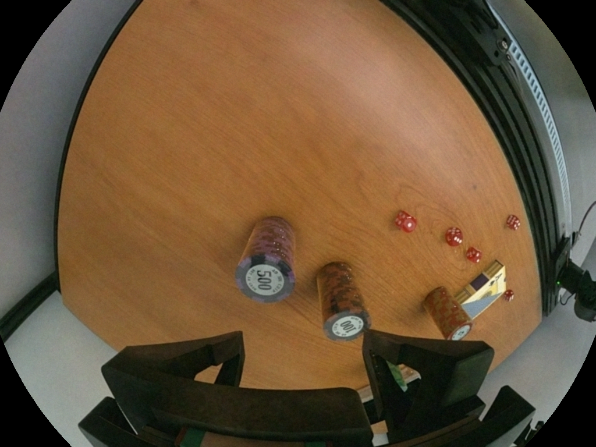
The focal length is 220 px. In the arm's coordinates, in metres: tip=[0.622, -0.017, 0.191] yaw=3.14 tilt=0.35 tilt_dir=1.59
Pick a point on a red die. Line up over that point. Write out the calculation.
Red die: pixel (404, 220)
Spot straight below the gripper: (300, 255)
Gap right in the image ≈ 0.093 m
Gap up in the image ≈ 0.042 m
Image right, in the arm's axes = (cos(yaw), sin(yaw)) = (cos(3.14), sin(3.14)) = (-1.000, 0.002)
Image up, in the arm's axes = (-sin(yaw), cos(yaw)) = (-0.002, -1.000)
Move = gap right · image right + gap up · image up = 0.093 · (-1.000, 0.002) + 0.042 · (-0.002, -1.000) = (-0.093, -0.042) m
Target = tip + move = (0.622, -0.017) + (-0.093, -0.042) = (0.529, -0.059) m
Distance to move = √((-0.093)² + (-0.042)²) = 0.102 m
Lined up before the move (within 0.02 m)? 0.102 ≥ 0.02, so no
